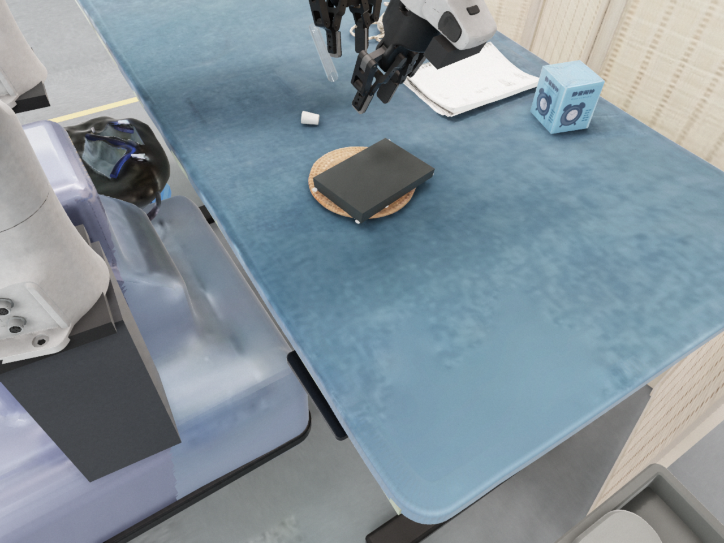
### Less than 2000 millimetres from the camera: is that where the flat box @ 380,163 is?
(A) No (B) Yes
B

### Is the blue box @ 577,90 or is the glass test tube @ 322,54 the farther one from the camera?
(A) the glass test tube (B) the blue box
A

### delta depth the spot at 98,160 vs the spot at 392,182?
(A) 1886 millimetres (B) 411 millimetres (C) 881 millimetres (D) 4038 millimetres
B

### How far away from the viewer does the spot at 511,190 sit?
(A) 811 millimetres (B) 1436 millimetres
A

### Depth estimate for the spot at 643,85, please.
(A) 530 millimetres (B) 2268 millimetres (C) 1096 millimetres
C

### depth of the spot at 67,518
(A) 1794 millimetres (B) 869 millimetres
B

